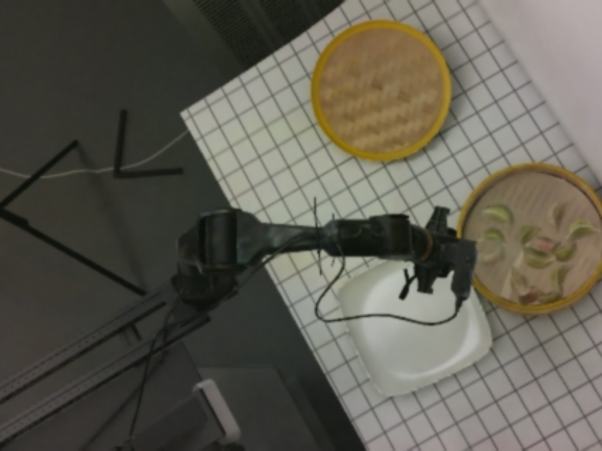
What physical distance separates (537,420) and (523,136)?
511 mm

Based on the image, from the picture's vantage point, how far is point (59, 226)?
297.4cm

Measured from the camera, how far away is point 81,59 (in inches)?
120.67

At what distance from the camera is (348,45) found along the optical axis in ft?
6.698

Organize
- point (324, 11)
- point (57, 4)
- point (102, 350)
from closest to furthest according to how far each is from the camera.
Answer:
point (324, 11), point (102, 350), point (57, 4)

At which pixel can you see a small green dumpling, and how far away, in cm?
[566, 252], 189.7 cm

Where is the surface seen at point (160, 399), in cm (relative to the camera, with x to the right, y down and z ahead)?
(-26.4, 32.6, 205.4)

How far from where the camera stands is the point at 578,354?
74.78 inches

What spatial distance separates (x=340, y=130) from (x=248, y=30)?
414 mm

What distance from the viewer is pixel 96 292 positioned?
291.3 cm

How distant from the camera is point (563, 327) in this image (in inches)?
75.35

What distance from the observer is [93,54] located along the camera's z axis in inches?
120.49

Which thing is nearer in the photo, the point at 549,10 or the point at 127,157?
the point at 549,10

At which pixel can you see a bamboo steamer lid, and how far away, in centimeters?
(377, 68), 204.7 centimeters

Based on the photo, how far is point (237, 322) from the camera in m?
2.816

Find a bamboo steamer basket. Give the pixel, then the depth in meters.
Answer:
(556, 172), 1.927 meters

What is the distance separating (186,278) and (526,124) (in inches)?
26.72

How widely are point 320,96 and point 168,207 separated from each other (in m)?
0.968

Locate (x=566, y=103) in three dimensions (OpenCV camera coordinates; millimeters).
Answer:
(445, -205, 1841)

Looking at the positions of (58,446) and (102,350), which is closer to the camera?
(58,446)
